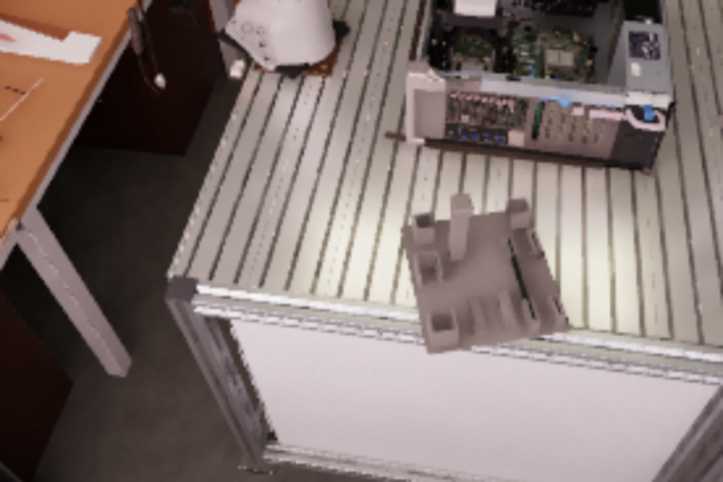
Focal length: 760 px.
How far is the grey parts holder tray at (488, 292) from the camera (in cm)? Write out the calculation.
True size: about 21.8 cm
Edge pixels: (467, 194), (499, 342)
Apparent size = sqrt((499 - 467)^2 + (342 - 194)^2) = 151 px
Distance from the camera = focal length * true size / apparent size = 760 * 21.8 / 151 = 109.7 cm
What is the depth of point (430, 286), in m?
1.130
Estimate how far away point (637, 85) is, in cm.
117.1
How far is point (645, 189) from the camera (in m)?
1.244
